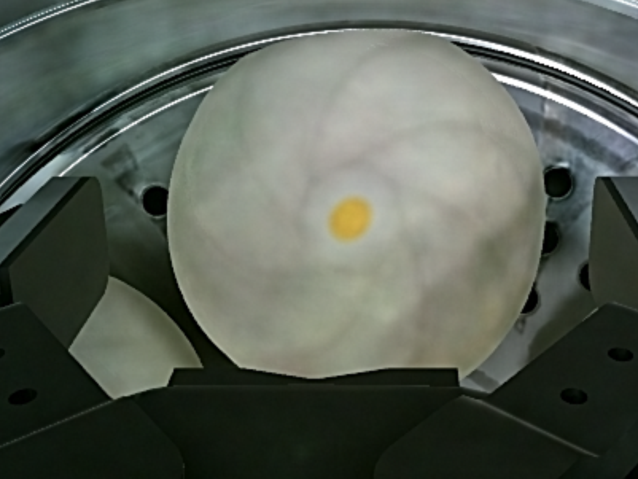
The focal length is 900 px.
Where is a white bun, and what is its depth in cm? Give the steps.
Position in the image: (295, 239)
Opposite edges: (167, 201), (545, 205)
Apparent size = sqrt((545 - 167)**2 + (205 - 201)**2) = 378 px
Actual size ~ 7.5 cm
Depth = focal length * actual size / apparent size = 900 * 7.5 / 378 = 17.9 cm
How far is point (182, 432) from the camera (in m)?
0.086
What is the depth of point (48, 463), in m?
0.069
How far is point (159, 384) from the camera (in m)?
0.176
